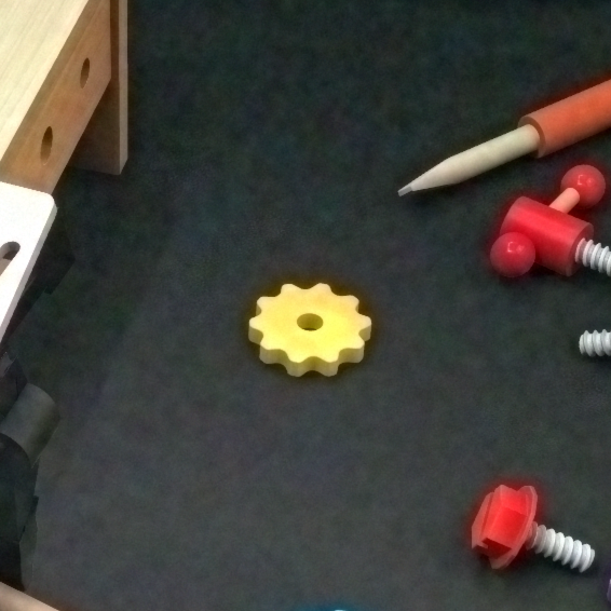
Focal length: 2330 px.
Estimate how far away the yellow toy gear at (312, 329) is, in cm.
103.1
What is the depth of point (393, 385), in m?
1.009
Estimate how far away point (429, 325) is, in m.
1.035
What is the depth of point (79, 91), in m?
1.020
